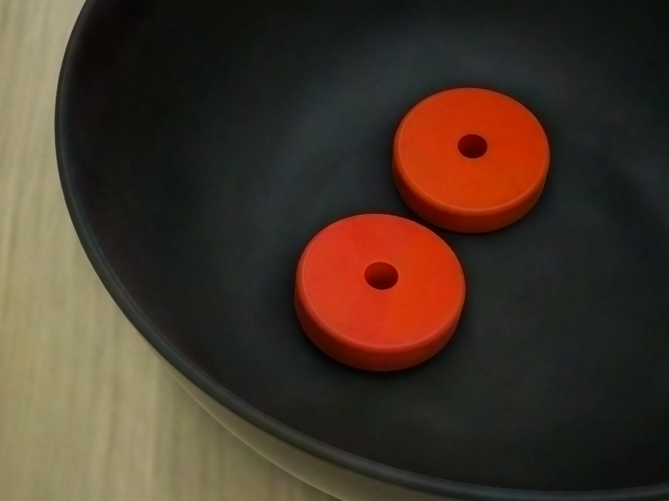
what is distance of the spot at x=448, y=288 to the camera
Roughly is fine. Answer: about 24 centimetres
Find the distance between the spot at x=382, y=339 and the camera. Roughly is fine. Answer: about 24 centimetres
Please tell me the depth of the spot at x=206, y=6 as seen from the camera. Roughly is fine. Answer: about 26 centimetres
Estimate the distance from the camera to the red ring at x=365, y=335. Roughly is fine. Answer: about 24 centimetres
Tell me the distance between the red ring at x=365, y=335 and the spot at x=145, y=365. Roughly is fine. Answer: about 5 centimetres
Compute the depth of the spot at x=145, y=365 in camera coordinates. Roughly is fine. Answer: about 25 centimetres
